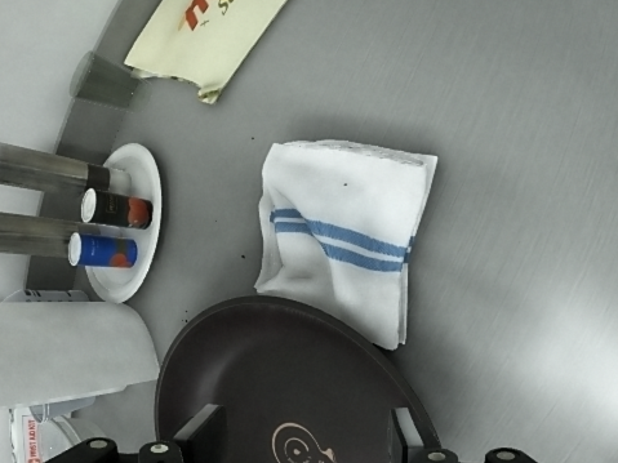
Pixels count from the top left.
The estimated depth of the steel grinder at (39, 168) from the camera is 0.351m.
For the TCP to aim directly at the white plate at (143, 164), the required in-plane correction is 0.248m to the left and 0.204m up.
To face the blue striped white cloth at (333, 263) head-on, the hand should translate 0.009m to the right and 0.067m up.
